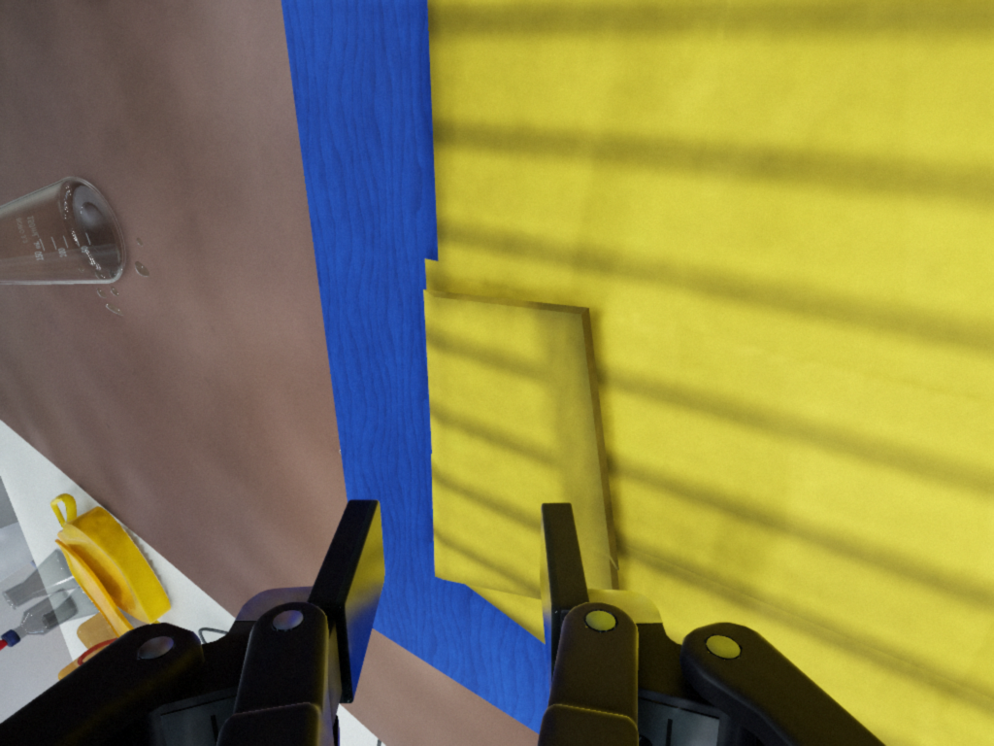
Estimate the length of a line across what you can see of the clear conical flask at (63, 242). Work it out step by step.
Physical size ≈ 8.0 cm
Edges: (63, 178), (63, 283)
Apparent size = 283 - 178 = 105 px
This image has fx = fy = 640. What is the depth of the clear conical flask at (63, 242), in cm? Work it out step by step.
Distance from the camera = focal length × physical size / apparent size = 640 × 8.0 / 105 = 48.8 cm
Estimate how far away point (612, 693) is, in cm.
8.7
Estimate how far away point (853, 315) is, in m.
0.127
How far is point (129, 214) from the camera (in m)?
0.481
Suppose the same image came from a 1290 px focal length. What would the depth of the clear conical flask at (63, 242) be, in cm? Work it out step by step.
Distance from the camera = focal length × physical size / apparent size = 1290 × 8.0 / 105 = 98.3 cm
